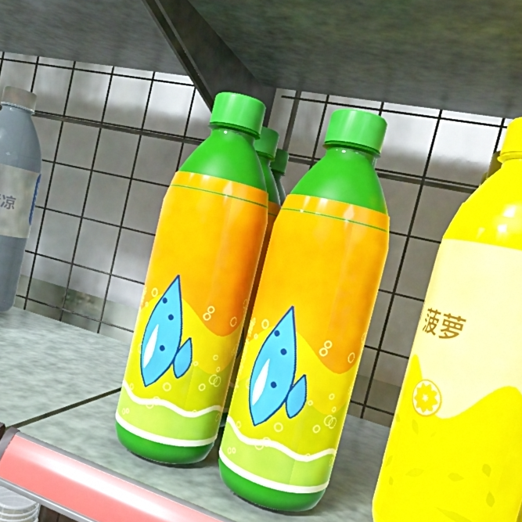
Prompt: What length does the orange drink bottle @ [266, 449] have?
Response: 21.1 centimeters.

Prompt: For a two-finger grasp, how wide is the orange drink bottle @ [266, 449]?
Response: 6.1 centimeters.

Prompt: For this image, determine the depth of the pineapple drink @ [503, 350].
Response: 26.3 centimeters.

